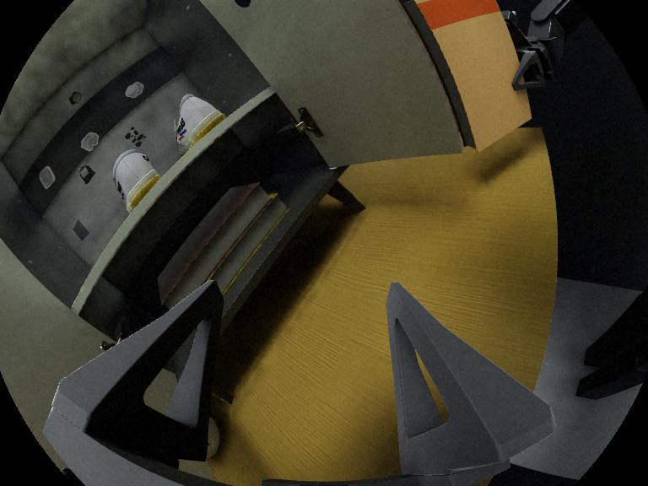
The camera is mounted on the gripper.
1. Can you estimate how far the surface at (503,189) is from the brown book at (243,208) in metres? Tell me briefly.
approx 0.455 meters
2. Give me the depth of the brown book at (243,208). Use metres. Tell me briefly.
Around 0.382 meters.
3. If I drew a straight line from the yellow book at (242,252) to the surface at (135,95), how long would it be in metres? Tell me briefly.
Somewhere around 0.493 meters.
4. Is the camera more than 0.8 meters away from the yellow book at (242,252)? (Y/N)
N.
